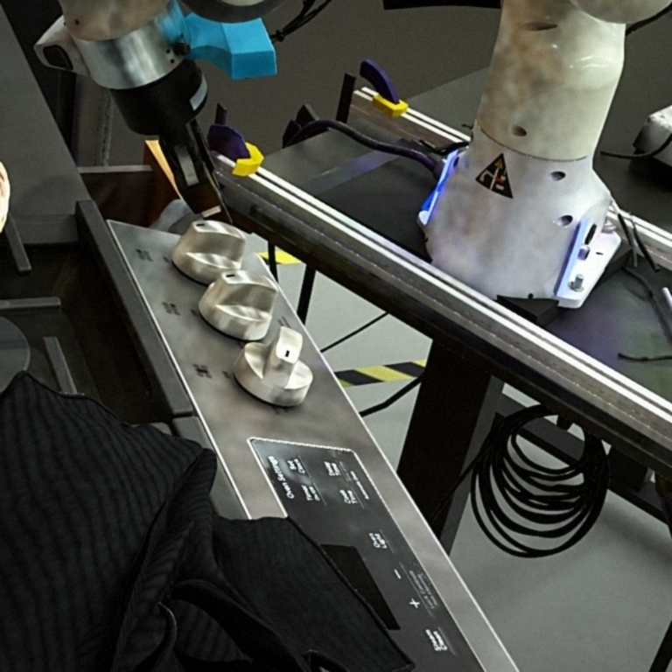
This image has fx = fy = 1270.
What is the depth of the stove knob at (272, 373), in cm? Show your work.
Physical span ~ 5.3 cm
Opposite edges: (259, 401), (294, 330)
Apparent span = sqrt((294 - 259)**2 + (401 - 330)**2) = 79 px
Distance from the camera = focal length * physical span / apparent span = 1270 * 5.3 / 79 = 85.2 cm
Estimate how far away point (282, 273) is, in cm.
273.5
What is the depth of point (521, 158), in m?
1.105
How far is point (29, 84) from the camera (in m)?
1.290
